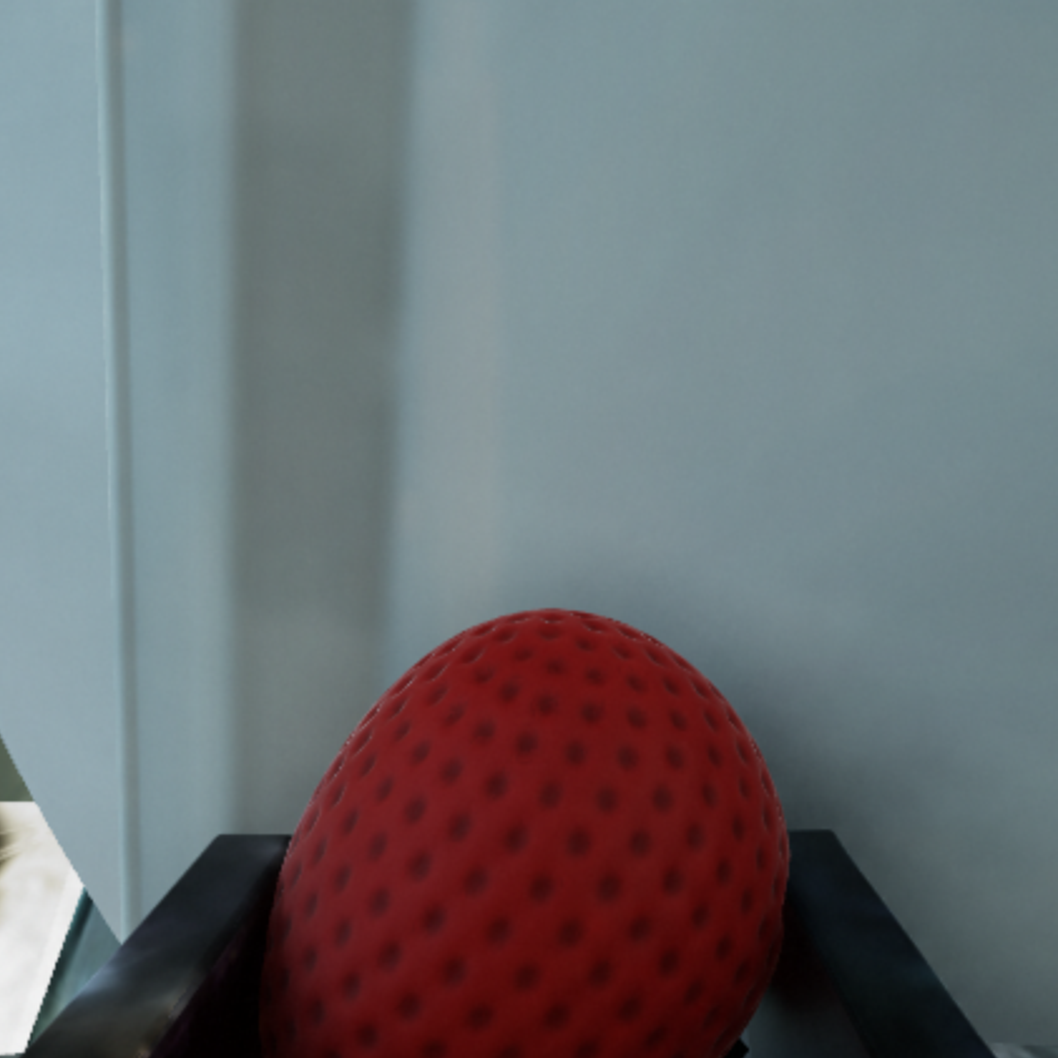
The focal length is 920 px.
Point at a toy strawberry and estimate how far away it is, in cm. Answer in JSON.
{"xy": [451, 951], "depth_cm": 5.9}
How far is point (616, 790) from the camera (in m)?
0.063
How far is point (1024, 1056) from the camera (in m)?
0.055
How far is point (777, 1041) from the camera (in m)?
0.072
